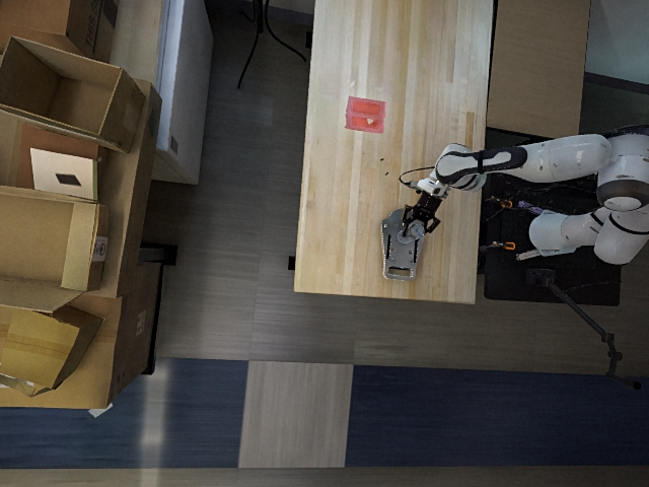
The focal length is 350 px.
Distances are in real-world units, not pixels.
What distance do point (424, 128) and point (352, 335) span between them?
1249 millimetres

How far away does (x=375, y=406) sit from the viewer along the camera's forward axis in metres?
2.132

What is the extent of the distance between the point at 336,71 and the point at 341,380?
165.5cm

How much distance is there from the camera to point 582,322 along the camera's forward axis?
238.7 centimetres

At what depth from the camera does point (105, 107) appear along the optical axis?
1.113 meters

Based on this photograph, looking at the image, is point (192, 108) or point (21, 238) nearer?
point (21, 238)

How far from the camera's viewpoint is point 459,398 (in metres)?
2.225

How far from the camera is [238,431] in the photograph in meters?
1.996

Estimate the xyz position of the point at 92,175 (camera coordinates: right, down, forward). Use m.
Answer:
(-0.671, -0.198, 1.022)

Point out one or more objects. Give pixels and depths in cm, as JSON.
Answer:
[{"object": "silver metal platform", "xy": [387, 228], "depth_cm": 137.2}, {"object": "open carton", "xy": [56, 268], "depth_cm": 107.9}, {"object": "coat stand", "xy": [259, 5], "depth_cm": 162.3}, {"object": "flat pink-red rectangle", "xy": [351, 99], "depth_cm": 138.6}]

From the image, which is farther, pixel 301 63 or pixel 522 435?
pixel 522 435

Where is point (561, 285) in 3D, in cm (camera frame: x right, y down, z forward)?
(100.8, 17.9, 150.4)

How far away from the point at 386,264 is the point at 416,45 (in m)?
0.902

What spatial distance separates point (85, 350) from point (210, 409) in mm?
893

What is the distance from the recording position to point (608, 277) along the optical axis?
5.067 feet

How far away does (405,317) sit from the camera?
2177 millimetres

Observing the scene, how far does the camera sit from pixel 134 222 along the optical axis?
1.175 meters

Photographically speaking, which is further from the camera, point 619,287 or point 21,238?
point 619,287
